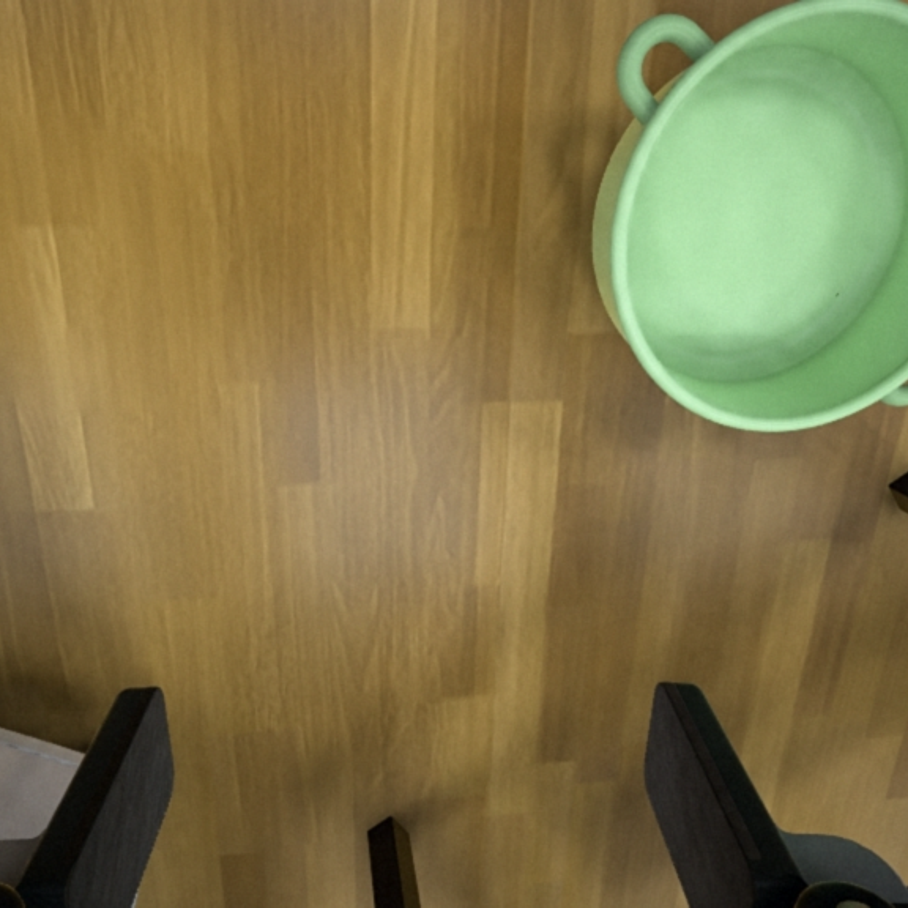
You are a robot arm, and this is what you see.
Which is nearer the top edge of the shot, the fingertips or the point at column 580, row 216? the point at column 580, row 216
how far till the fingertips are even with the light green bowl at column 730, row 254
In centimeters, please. roughly 23.5 cm
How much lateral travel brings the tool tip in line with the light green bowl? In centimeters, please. 14.1 cm right
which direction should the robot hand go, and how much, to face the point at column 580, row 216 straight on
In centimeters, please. 7.9 cm right, 5.9 cm up
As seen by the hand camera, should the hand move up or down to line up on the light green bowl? up
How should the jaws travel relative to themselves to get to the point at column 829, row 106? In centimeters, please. 17.6 cm right, 10.4 cm up, 24.1 cm forward
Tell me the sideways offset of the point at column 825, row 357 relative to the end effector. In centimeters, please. 18.6 cm right
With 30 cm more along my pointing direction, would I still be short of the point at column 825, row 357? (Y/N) N
